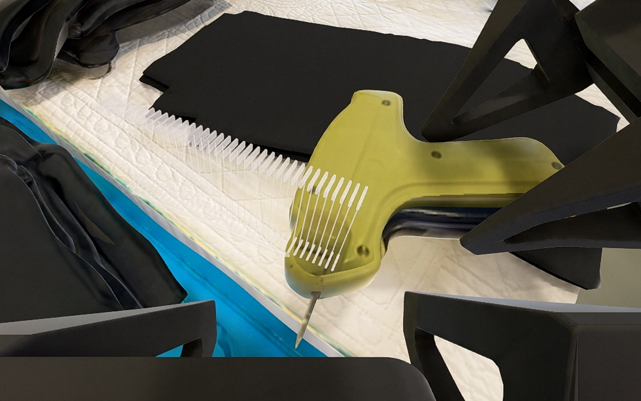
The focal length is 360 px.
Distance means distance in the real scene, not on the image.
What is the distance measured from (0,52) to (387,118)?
0.338m

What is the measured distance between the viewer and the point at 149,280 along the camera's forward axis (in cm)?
26.4

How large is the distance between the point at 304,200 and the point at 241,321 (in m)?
0.144

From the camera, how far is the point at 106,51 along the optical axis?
0.368m

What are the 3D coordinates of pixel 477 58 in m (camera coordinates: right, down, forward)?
(0.069, -0.062, 0.160)

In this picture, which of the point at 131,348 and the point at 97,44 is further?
the point at 97,44

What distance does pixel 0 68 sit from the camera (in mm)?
312

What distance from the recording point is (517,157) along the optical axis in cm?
17.9

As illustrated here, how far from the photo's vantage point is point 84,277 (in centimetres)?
23.1

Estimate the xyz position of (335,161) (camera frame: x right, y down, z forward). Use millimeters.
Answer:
(7, -18, 170)

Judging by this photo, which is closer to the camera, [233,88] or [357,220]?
[357,220]

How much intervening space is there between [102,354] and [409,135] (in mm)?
157

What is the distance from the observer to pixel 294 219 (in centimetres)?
15.6

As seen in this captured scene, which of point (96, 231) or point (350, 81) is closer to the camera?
point (96, 231)

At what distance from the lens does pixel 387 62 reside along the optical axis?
37.6cm

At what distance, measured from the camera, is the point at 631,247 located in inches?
5.36

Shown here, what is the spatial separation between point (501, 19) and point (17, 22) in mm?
369
